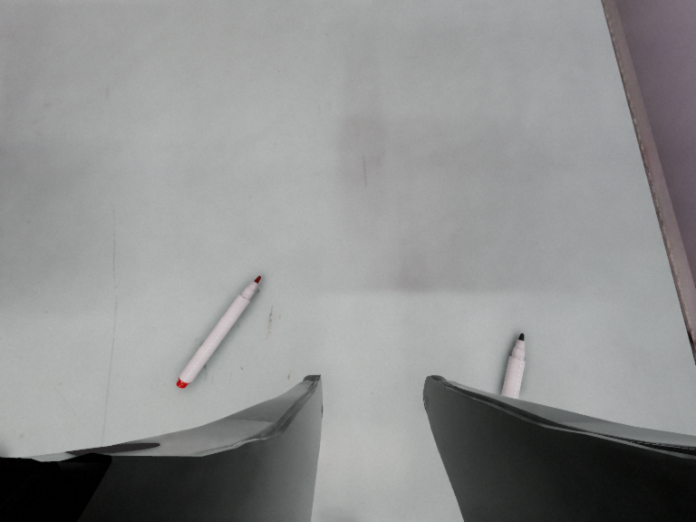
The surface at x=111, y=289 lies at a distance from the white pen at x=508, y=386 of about 295mm.
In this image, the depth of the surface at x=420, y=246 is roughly 186mm.
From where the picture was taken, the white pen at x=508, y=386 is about 161mm away.
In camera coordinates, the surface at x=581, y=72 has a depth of 219mm.
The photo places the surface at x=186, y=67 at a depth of 215mm.
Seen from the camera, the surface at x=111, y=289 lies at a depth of 177mm.
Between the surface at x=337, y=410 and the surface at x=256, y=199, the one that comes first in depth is the surface at x=337, y=410.
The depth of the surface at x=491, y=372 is 169mm.
